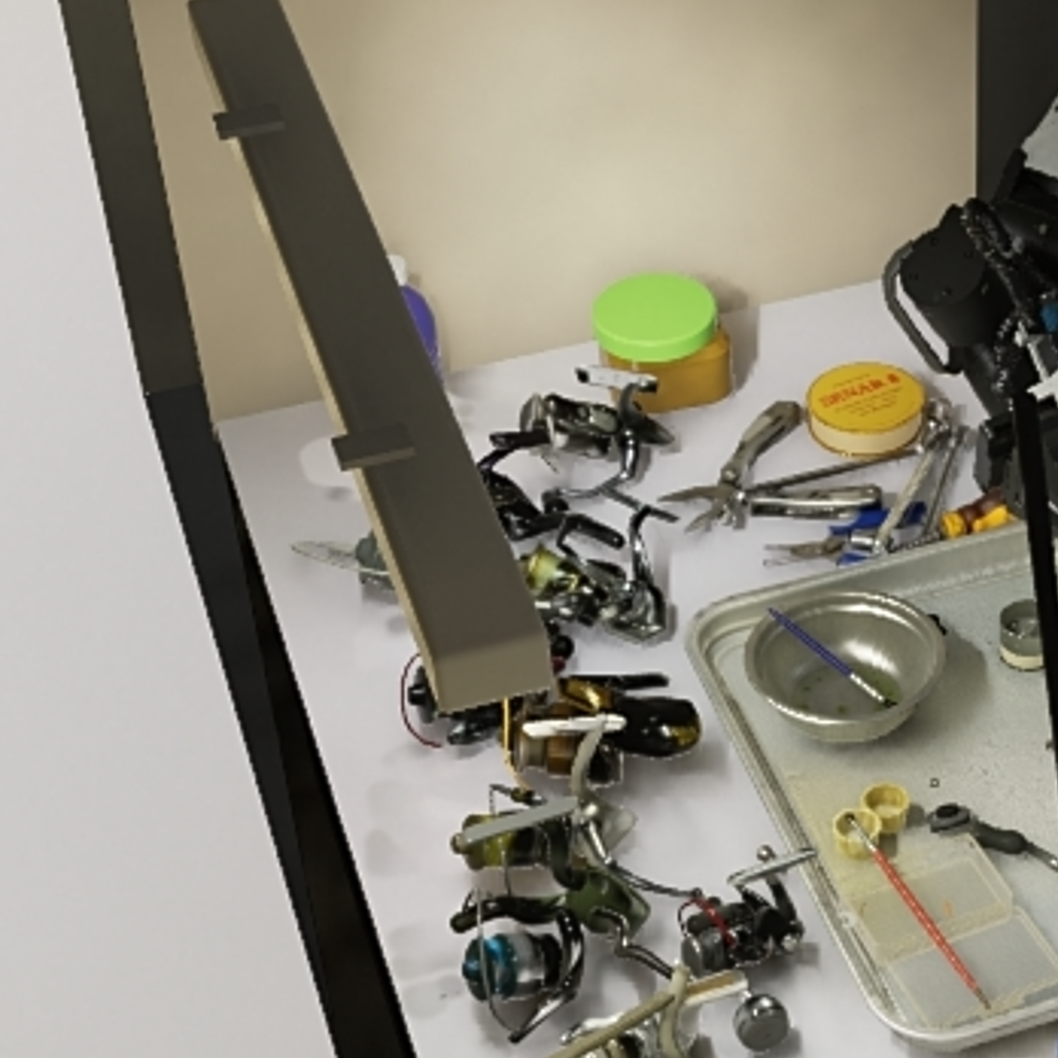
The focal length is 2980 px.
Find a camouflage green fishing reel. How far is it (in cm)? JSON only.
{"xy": [487, 968], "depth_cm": 175.7}
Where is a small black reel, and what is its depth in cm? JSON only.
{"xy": [737, 953], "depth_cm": 177.7}
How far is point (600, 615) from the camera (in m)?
2.026
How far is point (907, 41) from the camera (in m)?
2.277
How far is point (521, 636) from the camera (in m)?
1.256
